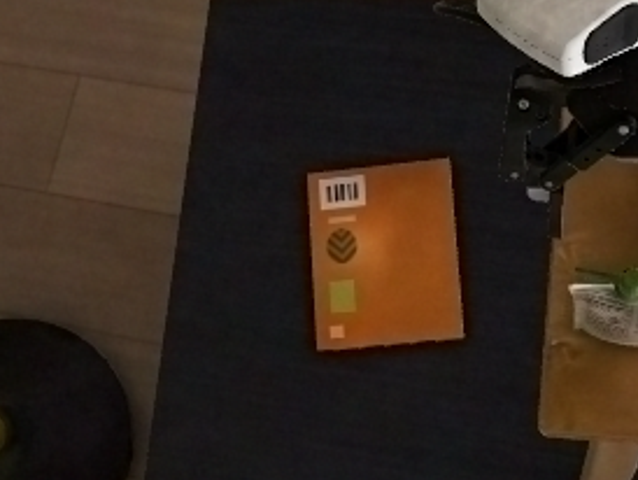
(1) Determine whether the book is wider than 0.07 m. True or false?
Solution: true
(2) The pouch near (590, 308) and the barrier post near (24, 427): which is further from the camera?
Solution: the barrier post
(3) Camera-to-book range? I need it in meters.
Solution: 1.59 m
